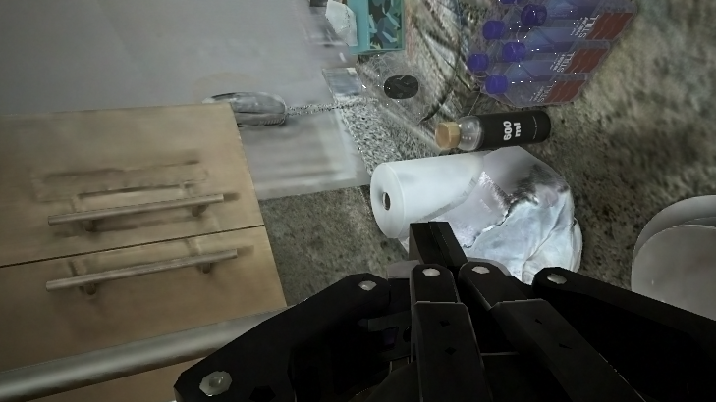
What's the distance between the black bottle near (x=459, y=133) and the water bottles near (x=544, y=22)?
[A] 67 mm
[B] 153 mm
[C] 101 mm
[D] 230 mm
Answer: D
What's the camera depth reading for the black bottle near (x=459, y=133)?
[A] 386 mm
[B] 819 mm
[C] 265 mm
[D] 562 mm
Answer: B
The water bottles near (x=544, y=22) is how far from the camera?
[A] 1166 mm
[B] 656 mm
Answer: B
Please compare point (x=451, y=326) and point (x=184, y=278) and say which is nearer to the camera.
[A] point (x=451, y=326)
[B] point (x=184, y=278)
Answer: A
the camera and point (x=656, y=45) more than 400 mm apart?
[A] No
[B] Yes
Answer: B
